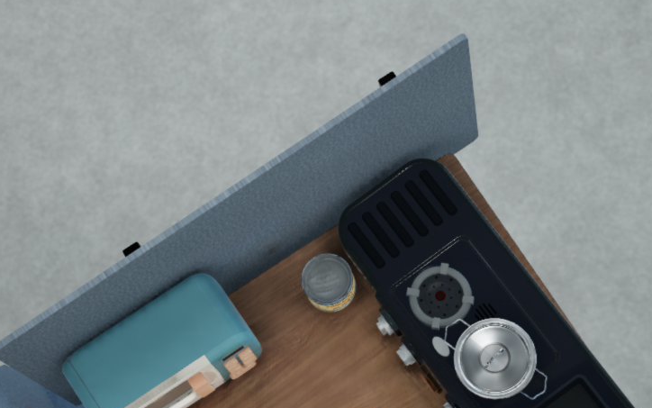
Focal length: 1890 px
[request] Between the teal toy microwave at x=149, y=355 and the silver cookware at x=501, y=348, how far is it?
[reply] The 3D distance between the silver cookware at x=501, y=348 and the teal toy microwave at x=149, y=355 comes to 0.43 m.
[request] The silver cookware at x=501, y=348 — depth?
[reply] Looking through the camera, the silver cookware at x=501, y=348 is about 2.33 m away.
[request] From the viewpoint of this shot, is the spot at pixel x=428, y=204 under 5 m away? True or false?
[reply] True
